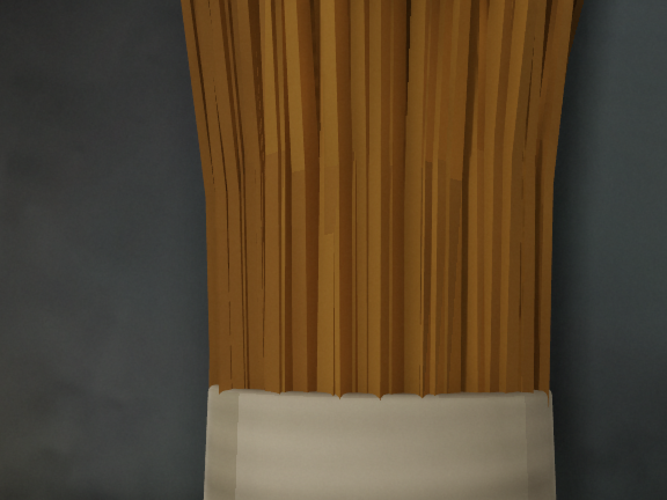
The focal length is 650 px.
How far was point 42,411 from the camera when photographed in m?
0.121

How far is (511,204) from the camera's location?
0.082 metres

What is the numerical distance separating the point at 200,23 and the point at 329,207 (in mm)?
34

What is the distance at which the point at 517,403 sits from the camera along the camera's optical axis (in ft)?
0.259

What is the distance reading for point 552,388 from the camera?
0.373 ft

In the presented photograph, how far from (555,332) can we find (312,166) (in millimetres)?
60

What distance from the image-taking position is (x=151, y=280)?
12.2 cm

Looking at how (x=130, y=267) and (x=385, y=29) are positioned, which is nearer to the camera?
(x=385, y=29)

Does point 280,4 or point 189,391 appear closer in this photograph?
point 280,4

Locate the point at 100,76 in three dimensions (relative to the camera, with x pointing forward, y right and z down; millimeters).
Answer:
(128, -45, -34)

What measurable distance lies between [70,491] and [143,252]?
45 millimetres

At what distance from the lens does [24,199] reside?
127mm

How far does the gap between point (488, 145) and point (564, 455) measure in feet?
0.199

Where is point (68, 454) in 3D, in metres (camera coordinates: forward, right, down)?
(0.120, -0.048, 0.037)

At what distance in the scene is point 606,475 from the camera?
0.111 m

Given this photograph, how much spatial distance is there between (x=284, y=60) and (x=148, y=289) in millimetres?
58

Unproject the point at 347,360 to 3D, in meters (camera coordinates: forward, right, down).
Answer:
(0.076, 0.002, 0.013)

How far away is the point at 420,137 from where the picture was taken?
3.04 inches

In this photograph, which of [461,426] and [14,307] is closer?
[461,426]

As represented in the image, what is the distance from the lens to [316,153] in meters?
0.081
